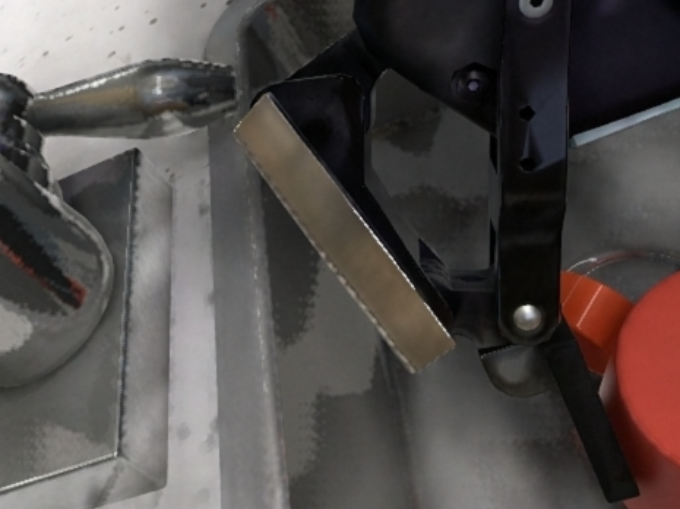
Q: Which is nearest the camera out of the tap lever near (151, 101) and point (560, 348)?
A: Point (560, 348).
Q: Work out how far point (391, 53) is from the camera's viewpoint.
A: 14 cm.
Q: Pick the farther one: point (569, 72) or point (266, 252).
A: Point (266, 252).
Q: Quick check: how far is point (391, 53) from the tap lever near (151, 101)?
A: 8 cm.
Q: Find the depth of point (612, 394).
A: 16 cm.
